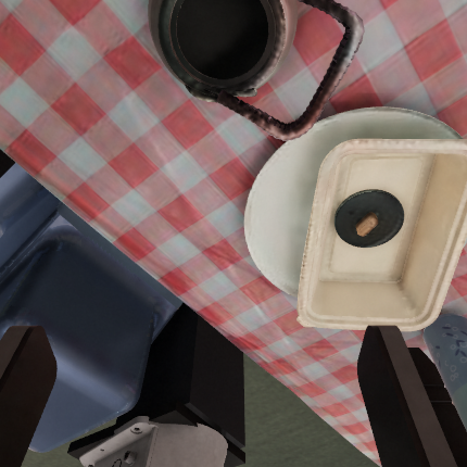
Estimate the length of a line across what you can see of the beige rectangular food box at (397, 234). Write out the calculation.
Real size ≈ 12.4 cm
Endpoints: (309, 218), (463, 246)
Size in pixels = √((463 − 309)² + (246 − 218)²) = 157 px
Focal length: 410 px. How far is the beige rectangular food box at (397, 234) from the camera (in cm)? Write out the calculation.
Distance = focal length × real size ÷ size in pixels = 410 × 12.4 ÷ 157 = 32.4 cm
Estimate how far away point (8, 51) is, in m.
0.304
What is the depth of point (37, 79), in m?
0.316
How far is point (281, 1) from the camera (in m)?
0.233
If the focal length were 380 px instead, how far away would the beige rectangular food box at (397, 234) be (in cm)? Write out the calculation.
Distance = focal length × real size ÷ size in pixels = 380 × 12.4 ÷ 157 = 30.0 cm
